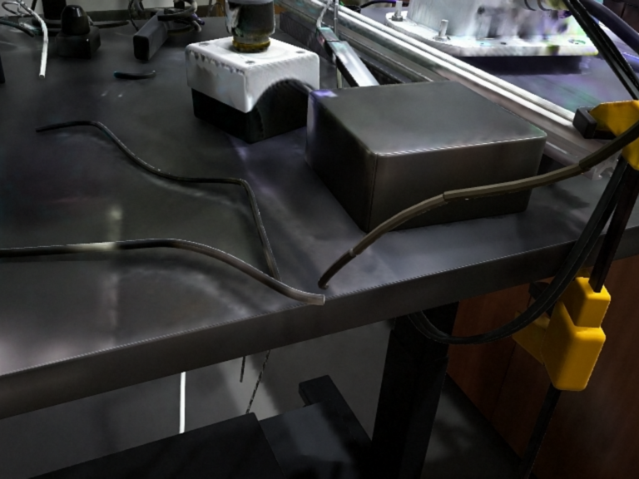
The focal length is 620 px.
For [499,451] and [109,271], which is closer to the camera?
[109,271]

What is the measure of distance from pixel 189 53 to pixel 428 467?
3.295 feet

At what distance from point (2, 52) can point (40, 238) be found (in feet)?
1.233

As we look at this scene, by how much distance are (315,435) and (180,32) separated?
750mm

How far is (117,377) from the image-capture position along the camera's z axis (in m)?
0.275

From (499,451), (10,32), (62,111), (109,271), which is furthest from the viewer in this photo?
(499,451)

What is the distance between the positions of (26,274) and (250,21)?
0.789ft

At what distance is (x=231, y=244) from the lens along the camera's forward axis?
0.344 m

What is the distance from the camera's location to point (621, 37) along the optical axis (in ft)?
1.548

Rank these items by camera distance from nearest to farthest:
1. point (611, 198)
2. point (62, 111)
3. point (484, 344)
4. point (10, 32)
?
point (611, 198), point (62, 111), point (10, 32), point (484, 344)

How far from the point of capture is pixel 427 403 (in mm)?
874

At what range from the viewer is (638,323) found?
0.858 meters

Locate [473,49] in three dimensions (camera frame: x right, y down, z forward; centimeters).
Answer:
(13.9, -17.2, 56.0)

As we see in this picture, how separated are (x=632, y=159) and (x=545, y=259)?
0.073 m

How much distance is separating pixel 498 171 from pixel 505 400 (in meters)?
0.890

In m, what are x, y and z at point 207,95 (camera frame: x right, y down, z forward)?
(-0.085, -0.110, 0.467)

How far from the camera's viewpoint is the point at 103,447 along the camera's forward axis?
3.936 feet

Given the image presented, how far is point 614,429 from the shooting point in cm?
93.2

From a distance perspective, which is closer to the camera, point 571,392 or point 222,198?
point 222,198

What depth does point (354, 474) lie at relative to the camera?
3.485 feet

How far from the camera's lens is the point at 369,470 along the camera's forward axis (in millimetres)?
1032

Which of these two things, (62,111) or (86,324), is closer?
(86,324)

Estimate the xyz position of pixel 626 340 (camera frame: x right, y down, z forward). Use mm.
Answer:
(434, 143, 881)
